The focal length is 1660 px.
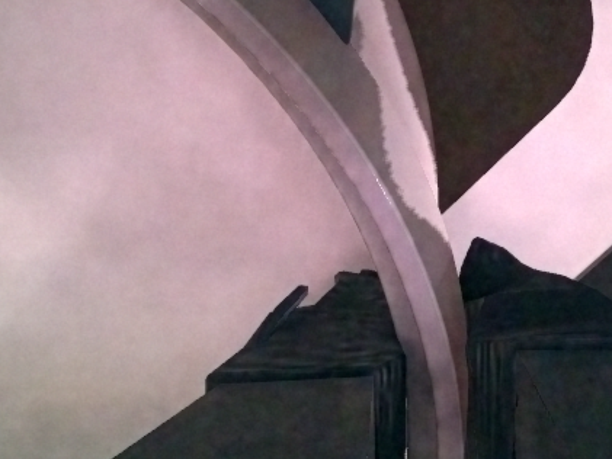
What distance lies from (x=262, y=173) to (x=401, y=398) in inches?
2.35

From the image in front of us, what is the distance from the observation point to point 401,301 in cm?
12.5

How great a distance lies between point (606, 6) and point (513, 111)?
17mm

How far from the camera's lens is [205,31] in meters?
0.172

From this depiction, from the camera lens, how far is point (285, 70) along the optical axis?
0.366 feet

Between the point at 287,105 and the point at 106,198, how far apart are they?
7.0cm

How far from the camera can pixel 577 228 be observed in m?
0.206

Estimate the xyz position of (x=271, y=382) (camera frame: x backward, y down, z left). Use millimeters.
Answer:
(-117, 11, 2)

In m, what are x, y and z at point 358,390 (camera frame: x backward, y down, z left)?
(-0.114, 0.011, -0.004)

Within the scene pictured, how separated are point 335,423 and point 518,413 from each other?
0.061 feet

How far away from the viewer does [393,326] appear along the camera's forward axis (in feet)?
0.428

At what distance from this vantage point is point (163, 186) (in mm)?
183

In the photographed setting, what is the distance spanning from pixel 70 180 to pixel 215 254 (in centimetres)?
1.8

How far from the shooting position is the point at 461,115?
197 mm

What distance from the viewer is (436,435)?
12.8cm

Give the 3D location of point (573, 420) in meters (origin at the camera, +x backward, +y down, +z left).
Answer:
(-0.102, 0.012, -0.017)

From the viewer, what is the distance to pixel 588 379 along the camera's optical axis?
0.364 ft
